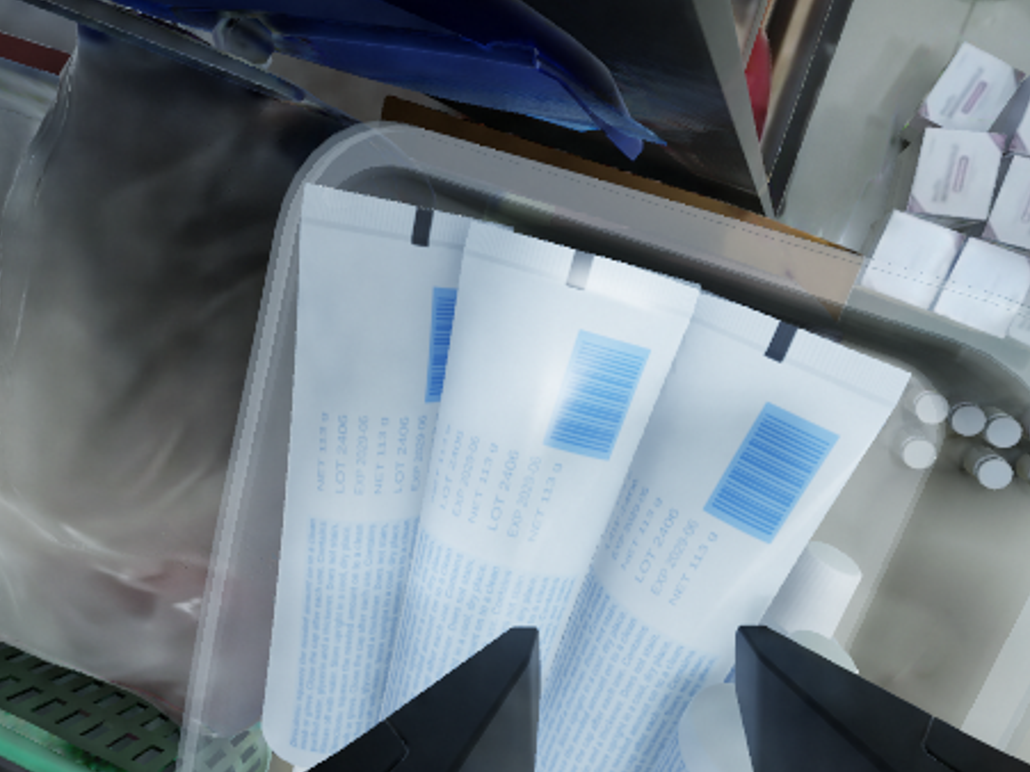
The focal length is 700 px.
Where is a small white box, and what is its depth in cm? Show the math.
Position in the image: (944, 188)
Edge pixels: (941, 221), (962, 130)
Apparent span = sqrt((962 - 941)**2 + (221 - 130)**2) = 93 px
Real span ~ 10.5 cm
Depth = focal length * real span / apparent span = 700 * 10.5 / 93 = 79.0 cm
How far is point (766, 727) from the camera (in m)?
0.09
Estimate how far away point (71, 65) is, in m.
0.19
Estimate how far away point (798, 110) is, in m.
0.93
